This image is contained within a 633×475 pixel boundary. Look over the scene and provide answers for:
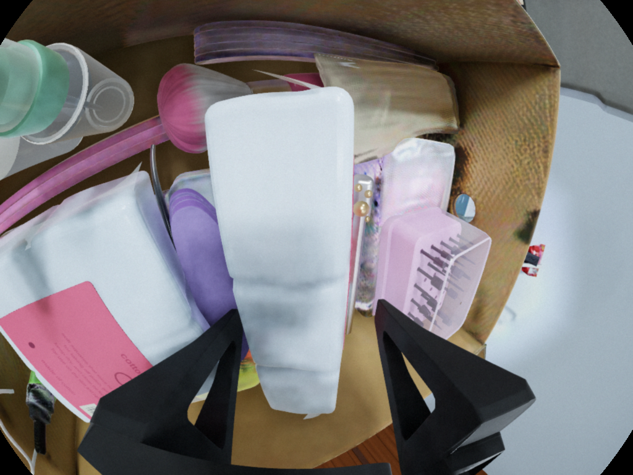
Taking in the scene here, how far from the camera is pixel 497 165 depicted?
0.443 feet

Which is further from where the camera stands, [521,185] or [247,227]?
[521,185]

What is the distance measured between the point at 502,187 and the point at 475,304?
9.4 cm

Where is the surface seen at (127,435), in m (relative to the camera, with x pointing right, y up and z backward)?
(-0.041, -0.043, -0.032)

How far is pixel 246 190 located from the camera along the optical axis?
6.0 centimetres

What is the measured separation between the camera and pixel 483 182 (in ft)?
0.486

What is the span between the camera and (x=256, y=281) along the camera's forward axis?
75 millimetres

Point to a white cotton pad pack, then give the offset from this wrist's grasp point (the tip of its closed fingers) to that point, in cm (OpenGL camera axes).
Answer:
(300, 330), offset (-0.1, 0.5, 3.3)

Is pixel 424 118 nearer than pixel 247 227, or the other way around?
pixel 247 227

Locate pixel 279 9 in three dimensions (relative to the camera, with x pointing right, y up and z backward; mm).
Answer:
(-16, 98, -78)

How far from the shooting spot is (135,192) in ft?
0.207

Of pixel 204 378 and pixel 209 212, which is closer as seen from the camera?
pixel 204 378

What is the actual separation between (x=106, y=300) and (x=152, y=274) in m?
0.020

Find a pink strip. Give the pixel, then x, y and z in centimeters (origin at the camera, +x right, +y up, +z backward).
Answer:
(112,145), at (-8.8, 4.0, -8.0)

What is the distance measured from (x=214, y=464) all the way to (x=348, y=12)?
0.507ft

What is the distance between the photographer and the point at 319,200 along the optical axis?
0.059 meters

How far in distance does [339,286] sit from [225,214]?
0.039 metres

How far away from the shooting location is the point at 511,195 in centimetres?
13.1

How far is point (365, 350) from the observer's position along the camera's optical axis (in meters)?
0.177
